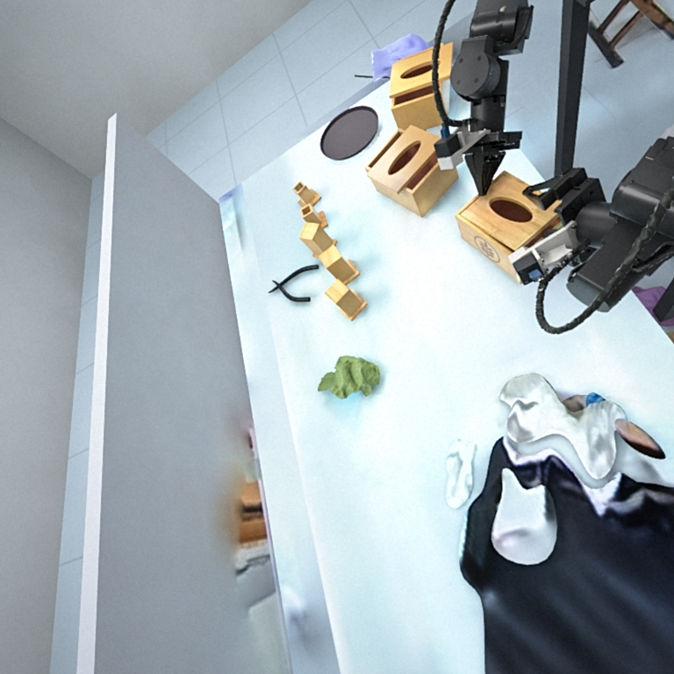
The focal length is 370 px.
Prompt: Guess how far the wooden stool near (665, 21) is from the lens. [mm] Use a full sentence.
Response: The estimated depth of the wooden stool near (665, 21) from the camera is 1460 millimetres.

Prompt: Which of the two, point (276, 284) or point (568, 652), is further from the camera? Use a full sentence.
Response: Of point (276, 284) and point (568, 652), the one farther from the camera is point (276, 284).

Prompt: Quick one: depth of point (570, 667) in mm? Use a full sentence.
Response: The z-distance from the camera to point (570, 667) is 494 millimetres.

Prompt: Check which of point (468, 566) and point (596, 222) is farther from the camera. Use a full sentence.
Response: Checking point (468, 566) against point (596, 222), the farther from the camera turns out to be point (468, 566).

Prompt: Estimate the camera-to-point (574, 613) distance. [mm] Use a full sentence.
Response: Point (574, 613) is at a depth of 511 millimetres.

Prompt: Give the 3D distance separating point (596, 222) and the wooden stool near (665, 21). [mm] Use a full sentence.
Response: The Euclidean distance from point (596, 222) to the wooden stool near (665, 21) measures 1746 millimetres.

